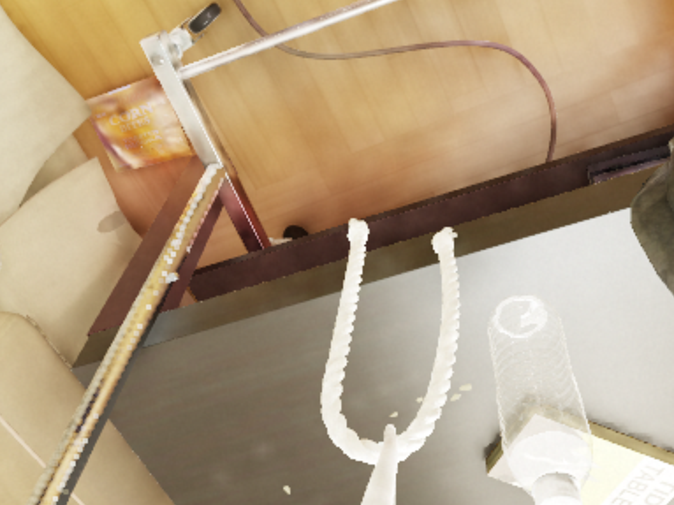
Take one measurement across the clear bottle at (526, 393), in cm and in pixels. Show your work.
Physical span ~ 5.9 cm
Edges: (496, 398), (577, 387)
Span in pixels = sqrt((577 - 496)**2 + (398 - 387)**2) = 82 px
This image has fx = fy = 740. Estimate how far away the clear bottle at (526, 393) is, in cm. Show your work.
Depth = focal length * physical span / span in pixels = 740 * 5.9 / 82 = 53.2 cm
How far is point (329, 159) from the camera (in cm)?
108.2
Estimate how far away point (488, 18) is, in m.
0.977
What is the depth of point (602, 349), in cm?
65.9
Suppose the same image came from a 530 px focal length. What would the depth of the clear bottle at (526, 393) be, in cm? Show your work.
Depth = focal length * physical span / span in pixels = 530 * 5.9 / 82 = 38.1 cm
